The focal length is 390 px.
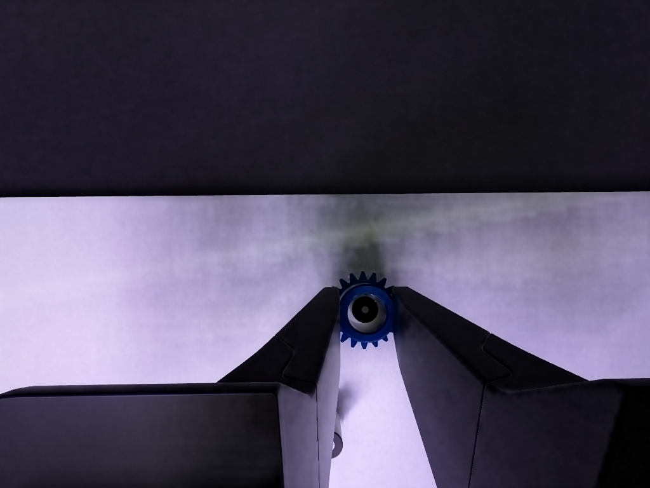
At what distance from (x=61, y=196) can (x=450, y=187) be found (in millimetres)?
141

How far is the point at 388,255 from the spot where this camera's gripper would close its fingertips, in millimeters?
31

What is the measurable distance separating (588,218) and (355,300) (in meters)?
0.088

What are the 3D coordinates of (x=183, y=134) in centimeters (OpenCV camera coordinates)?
(-5.2, -4.0, 14.4)

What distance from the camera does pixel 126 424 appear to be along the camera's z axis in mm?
35

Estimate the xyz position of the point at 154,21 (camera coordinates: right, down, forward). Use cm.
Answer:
(-6.4, -8.3, 14.7)

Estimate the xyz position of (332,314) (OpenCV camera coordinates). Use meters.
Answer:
(0.002, 0.015, 0.084)

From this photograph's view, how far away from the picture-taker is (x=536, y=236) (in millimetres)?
135

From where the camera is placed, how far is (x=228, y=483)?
3.7 cm

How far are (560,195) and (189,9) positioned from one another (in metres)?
0.151

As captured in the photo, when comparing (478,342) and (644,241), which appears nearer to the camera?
(478,342)

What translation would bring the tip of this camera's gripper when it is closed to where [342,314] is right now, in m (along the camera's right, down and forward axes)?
(-0.005, 0.002, -0.005)

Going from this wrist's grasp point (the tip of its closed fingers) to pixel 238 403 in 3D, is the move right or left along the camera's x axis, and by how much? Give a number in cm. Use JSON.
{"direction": "left", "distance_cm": 1.7}

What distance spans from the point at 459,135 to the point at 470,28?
0.041 meters

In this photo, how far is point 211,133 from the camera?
5.68 inches

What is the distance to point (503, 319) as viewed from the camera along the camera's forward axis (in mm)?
133

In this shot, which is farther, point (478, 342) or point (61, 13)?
point (61, 13)

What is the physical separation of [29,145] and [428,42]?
15.2 cm

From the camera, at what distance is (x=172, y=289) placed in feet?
0.439

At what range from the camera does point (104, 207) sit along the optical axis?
0.136m

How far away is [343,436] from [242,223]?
79mm

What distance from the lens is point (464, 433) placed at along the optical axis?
0.209ft

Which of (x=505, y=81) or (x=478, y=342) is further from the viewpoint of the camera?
(x=505, y=81)

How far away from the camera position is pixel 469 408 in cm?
6.1

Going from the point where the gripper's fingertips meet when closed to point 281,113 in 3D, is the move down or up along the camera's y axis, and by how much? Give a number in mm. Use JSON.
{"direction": "up", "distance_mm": 65}
